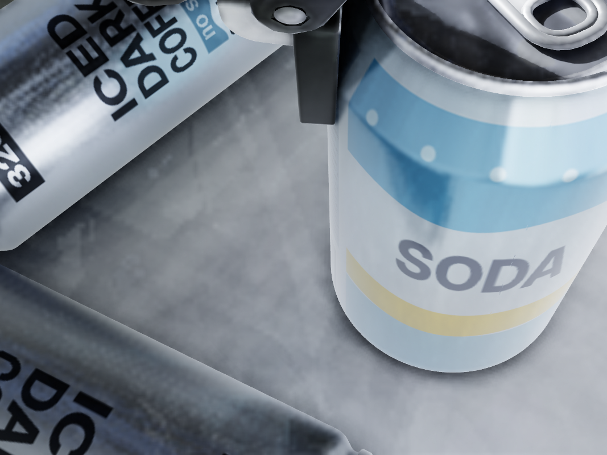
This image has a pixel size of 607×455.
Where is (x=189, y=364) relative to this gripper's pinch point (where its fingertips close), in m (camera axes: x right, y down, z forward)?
(-0.063, 0.058, 0.019)

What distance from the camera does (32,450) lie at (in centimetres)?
16.4

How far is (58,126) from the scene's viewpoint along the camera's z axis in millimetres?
217

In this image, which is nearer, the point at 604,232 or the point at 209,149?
the point at 604,232

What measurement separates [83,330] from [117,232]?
0.074 m

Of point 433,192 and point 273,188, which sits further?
point 273,188

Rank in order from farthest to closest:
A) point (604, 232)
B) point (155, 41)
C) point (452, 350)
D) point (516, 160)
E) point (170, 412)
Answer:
1. point (604, 232)
2. point (155, 41)
3. point (452, 350)
4. point (170, 412)
5. point (516, 160)

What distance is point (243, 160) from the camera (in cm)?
26.4

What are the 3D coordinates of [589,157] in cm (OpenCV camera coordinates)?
(4.7, -1.1, 13.1)

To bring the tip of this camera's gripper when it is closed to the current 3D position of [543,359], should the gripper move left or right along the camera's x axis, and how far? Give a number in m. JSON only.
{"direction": "right", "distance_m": 0.031}

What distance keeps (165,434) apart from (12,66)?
108mm

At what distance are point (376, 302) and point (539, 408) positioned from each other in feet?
0.202

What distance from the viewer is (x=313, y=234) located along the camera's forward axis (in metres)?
0.250

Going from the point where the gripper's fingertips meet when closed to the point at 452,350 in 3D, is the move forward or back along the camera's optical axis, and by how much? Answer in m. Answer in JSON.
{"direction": "forward", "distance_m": 0.037}

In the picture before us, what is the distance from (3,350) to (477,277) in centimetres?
10.2

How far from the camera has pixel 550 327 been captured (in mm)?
233

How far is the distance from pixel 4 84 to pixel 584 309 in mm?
172

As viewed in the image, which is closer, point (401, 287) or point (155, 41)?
point (401, 287)

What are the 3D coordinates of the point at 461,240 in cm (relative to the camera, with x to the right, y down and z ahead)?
(3.0, 0.3, 15.3)

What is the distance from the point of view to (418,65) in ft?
0.423

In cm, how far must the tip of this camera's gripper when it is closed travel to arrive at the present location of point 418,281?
4.1

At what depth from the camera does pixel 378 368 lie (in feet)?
0.750

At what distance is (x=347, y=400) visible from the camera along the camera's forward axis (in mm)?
225

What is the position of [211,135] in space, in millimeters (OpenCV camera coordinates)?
(-30, -31, 269)

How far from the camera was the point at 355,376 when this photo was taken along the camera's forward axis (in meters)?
0.228

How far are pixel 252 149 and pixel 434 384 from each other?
97 mm

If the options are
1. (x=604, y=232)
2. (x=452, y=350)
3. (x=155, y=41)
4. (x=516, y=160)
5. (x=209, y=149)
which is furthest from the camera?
(x=209, y=149)
